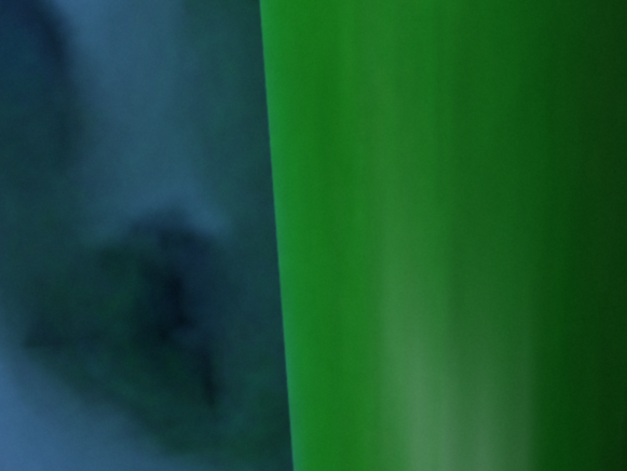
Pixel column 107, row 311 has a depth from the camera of 11.0 cm.
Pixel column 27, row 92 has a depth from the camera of 11.7 cm.
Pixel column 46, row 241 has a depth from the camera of 11.0 cm.
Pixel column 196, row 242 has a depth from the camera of 11.2 cm.
